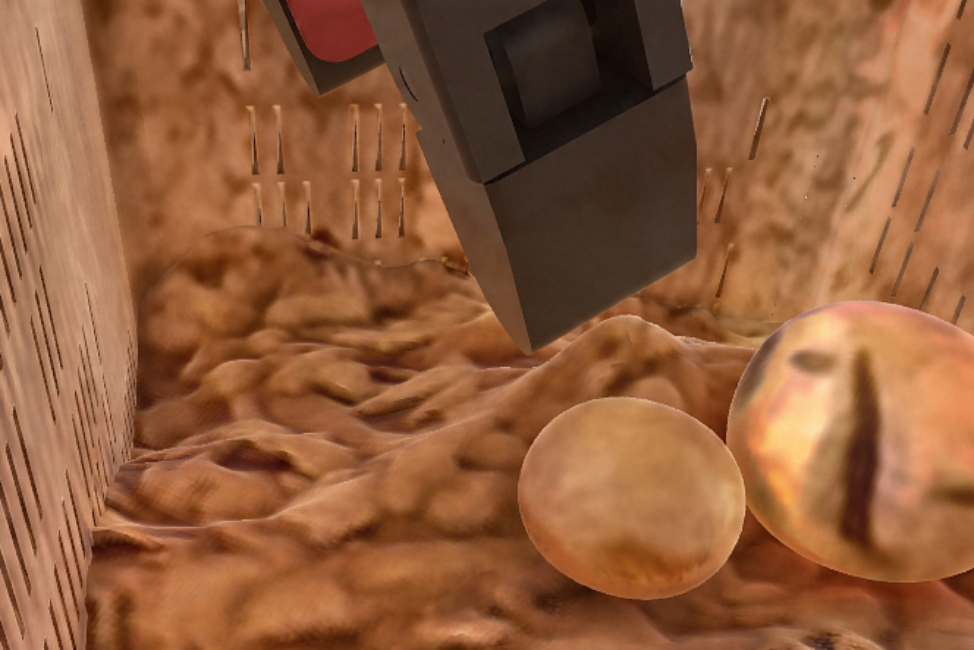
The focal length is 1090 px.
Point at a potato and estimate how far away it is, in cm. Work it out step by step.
Position in the image: (624, 523)
Endpoints: (531, 447), (733, 548)
Apparent size = √((733 − 531)² + (548 − 447)²) = 226 px
True size ≈ 5.7 cm
Depth = focal length × true size ÷ apparent size = 1090 × 5.7 ÷ 226 = 27.5 cm
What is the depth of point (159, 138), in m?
0.428
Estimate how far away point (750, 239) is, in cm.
53.0
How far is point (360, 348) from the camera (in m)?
0.442
